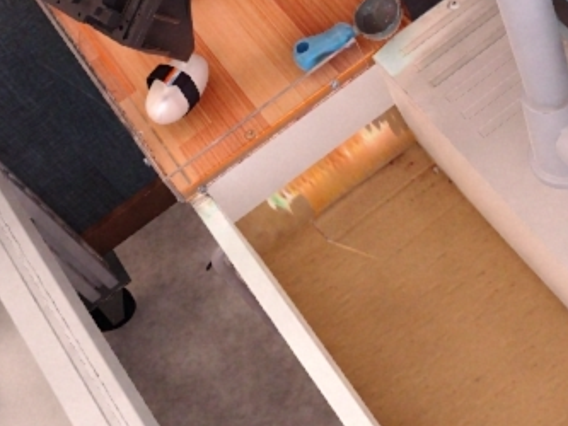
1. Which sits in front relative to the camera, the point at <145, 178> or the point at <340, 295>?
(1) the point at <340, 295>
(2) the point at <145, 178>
(1)
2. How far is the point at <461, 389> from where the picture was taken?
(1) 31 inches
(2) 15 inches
(1)
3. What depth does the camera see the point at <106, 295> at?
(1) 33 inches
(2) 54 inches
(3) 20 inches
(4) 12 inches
(2)
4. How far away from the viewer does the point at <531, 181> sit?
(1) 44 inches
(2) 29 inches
(2)
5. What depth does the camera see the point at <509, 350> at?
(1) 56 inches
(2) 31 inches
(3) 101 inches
(2)
